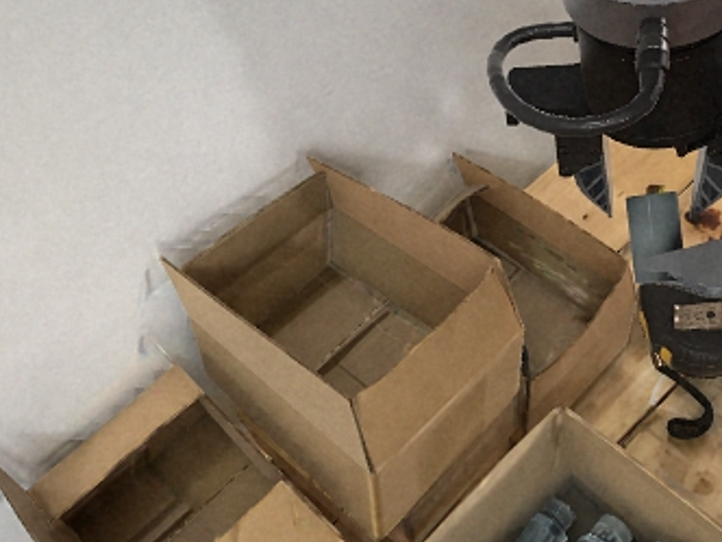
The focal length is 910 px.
- pixel (638, 220) depth from viewpoint: 49 cm
- the empty cardboard box located at (316, 314) depth from viewpoint: 64 cm
- the grey coupler located at (662, 227) depth from viewpoint: 48 cm
- pixel (577, 133) depth from viewpoint: 32 cm
